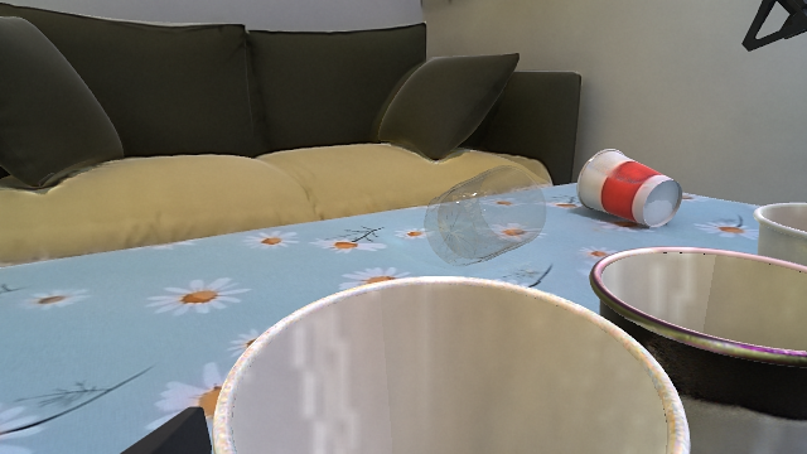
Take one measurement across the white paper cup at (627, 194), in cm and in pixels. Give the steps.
True span ≈ 6.5 cm
Endpoints: (621, 218), (637, 161)
Apparent span = √((637 - 621)² + (218 - 161)²) = 59 px
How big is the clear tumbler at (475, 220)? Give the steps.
True span ≈ 11.1 cm
Endpoints: (429, 243), (541, 190)
Apparent span = √((541 - 429)² + (243 - 190)²) = 124 px
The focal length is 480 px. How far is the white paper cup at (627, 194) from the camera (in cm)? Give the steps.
Distance = focal length × true span / apparent span = 480 × 6.5 / 59 = 52.9 cm
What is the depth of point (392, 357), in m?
0.12
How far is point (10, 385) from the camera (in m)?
0.25
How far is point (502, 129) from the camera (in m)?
1.25
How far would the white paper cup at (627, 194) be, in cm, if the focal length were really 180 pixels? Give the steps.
Distance = focal length × true span / apparent span = 180 × 6.5 / 59 = 19.8 cm
